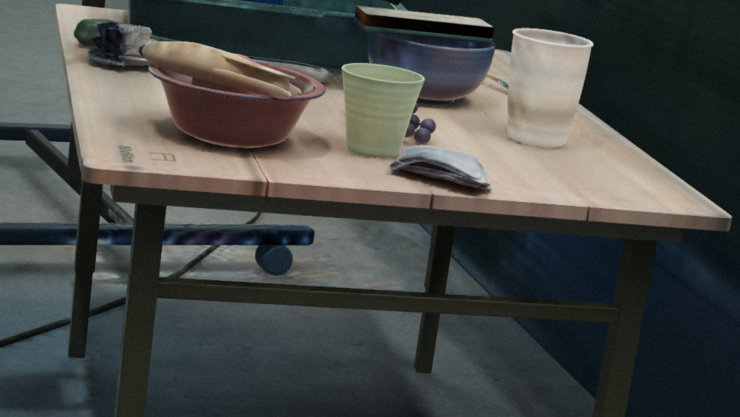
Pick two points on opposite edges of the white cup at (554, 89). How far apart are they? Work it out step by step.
Actual size ≈ 7.6 cm
Edge pixels: (508, 83), (581, 93)
Size in the image = √((581 − 508)² + (93 − 83)²) = 74 px
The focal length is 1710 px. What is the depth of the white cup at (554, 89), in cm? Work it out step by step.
Distance from the camera = focal length × actual size ÷ size in the image = 1710 × 7.6 ÷ 74 = 175.6 cm
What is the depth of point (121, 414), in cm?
155.8
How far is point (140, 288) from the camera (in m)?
1.527
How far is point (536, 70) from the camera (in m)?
1.749
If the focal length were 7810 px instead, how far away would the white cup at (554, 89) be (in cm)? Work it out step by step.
Distance from the camera = focal length × actual size ÷ size in the image = 7810 × 7.6 ÷ 74 = 802.1 cm
